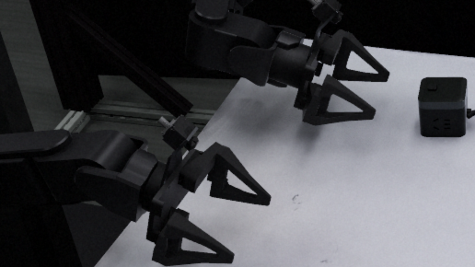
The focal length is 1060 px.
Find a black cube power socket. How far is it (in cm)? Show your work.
Location: (450, 106)
Opposite edges: (444, 77), (444, 137)
Size in pixels = 137 - 77 = 60 px
True size ≈ 7.9 cm
Distance from the camera = focal length * true size / size in pixels = 1060 * 7.9 / 60 = 139.6 cm
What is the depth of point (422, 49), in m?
2.605
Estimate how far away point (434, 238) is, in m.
1.237
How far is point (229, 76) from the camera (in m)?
2.798
